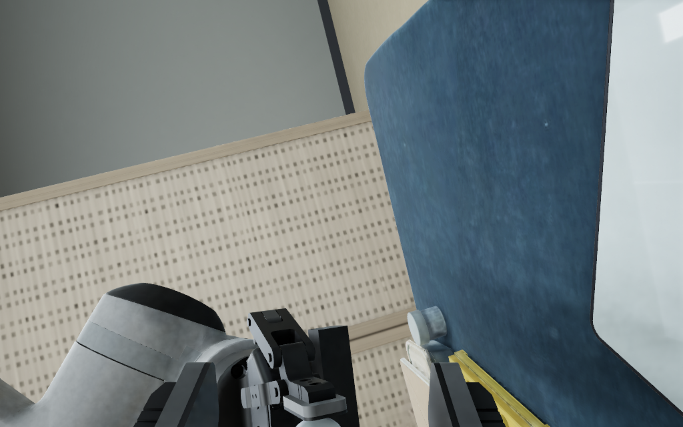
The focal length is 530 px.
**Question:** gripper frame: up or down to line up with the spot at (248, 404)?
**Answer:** Shift down.

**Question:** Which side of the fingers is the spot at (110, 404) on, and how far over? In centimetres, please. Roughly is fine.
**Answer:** Best guess: 18 centimetres left.

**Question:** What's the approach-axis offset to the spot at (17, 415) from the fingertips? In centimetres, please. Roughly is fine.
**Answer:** About 22 centimetres, forward only.

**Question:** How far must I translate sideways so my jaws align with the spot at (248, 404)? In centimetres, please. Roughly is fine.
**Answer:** 5 centimetres left, approximately.

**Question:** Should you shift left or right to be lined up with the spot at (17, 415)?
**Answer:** Left, no doubt.

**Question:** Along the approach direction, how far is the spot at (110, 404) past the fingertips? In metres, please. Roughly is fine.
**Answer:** That'd be 0.22 metres.

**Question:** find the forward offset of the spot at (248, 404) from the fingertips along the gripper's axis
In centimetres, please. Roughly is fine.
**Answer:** 15 centimetres from the fingertips.

